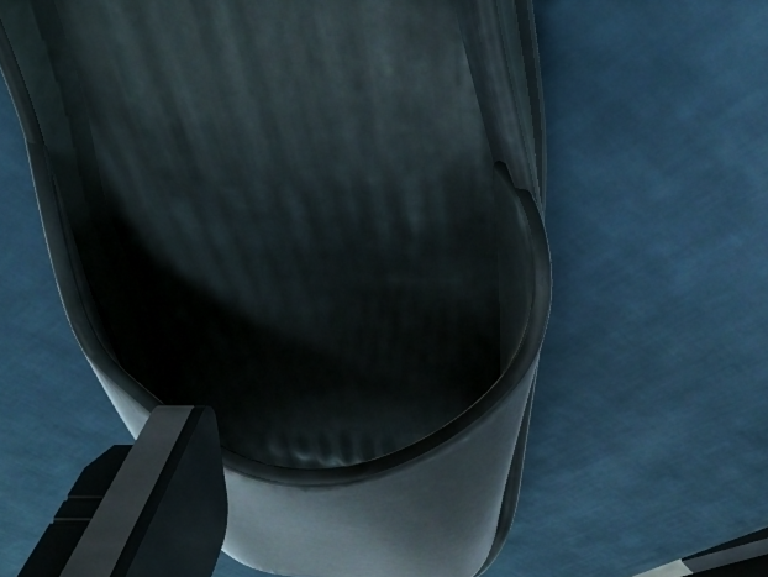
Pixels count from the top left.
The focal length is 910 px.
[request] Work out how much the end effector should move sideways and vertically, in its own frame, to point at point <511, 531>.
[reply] 0.7 centimetres to the right, 13.2 centimetres down.
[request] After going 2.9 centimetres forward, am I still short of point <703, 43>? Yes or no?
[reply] Yes.
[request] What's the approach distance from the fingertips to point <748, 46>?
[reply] About 7.1 centimetres.
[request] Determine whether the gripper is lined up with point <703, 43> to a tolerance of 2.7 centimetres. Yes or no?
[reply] No.
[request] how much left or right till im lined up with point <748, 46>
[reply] 4.6 centimetres to the right.
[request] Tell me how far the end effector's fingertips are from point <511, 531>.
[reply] About 18.8 centimetres.
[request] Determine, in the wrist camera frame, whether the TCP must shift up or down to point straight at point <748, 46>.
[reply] Up.
